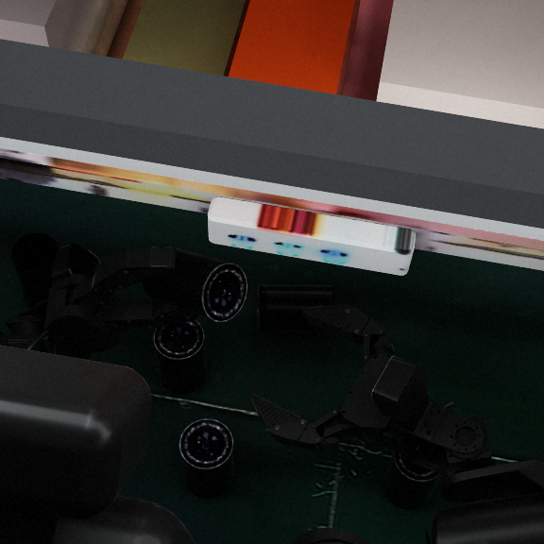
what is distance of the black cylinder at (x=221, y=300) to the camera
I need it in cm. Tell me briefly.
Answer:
That's 100.6 cm.
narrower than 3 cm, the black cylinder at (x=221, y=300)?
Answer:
No.
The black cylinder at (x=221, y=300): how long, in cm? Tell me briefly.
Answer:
8.5 cm or so.
